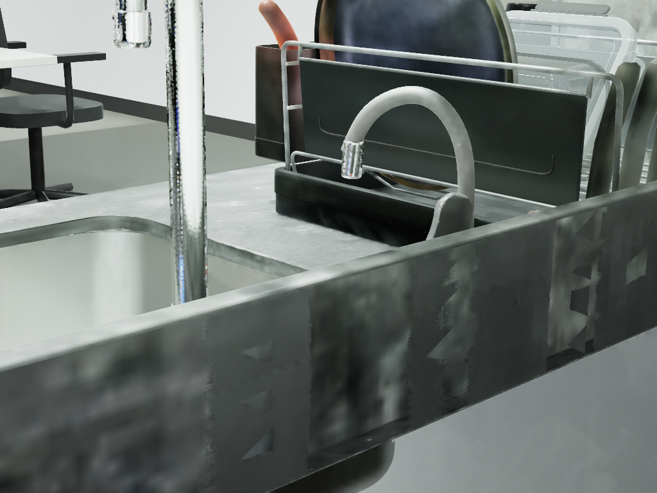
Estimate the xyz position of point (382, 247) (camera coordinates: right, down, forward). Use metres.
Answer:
(0.047, 0.001, 0.972)

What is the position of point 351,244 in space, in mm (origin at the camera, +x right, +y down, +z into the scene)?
(20, -2, 980)

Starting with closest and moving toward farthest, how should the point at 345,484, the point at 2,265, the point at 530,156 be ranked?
the point at 345,484, the point at 530,156, the point at 2,265

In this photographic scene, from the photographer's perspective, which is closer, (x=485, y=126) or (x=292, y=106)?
(x=485, y=126)

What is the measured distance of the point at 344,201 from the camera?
3.298ft

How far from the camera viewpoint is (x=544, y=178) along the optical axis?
33.45 inches

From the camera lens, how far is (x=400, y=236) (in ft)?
3.163

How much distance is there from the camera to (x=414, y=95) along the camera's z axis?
0.733 meters

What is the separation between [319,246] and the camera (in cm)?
97.1

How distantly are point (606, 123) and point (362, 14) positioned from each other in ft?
0.938

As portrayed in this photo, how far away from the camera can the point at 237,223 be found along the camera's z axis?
1.047 meters

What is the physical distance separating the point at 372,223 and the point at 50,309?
318mm

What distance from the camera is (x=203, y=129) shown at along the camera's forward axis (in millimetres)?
550

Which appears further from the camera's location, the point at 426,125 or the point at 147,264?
the point at 147,264

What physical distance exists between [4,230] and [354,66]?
0.349 m

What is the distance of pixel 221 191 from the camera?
1.176 meters

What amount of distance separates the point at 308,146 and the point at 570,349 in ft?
1.275
